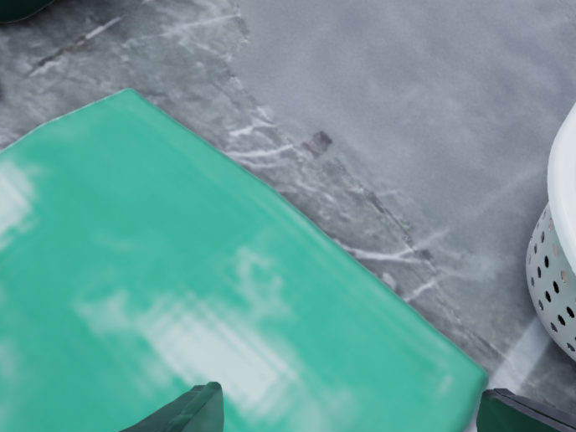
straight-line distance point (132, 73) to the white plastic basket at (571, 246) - 22.4 cm.
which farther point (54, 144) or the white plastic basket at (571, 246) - Point (54, 144).
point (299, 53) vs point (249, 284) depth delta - 6.6 cm.
